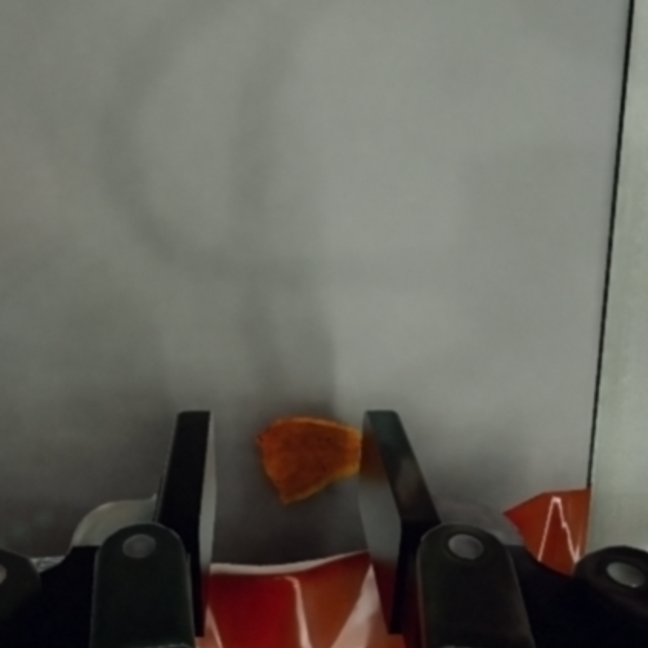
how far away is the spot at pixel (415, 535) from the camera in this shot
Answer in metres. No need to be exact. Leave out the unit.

0.10

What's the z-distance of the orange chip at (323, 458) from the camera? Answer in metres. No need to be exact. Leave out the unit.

0.16

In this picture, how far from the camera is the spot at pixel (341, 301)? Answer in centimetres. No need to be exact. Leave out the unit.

15

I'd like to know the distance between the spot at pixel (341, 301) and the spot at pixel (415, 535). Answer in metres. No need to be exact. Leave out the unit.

0.06

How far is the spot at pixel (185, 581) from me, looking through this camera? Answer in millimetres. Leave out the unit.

86

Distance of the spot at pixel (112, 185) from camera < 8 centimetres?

No.

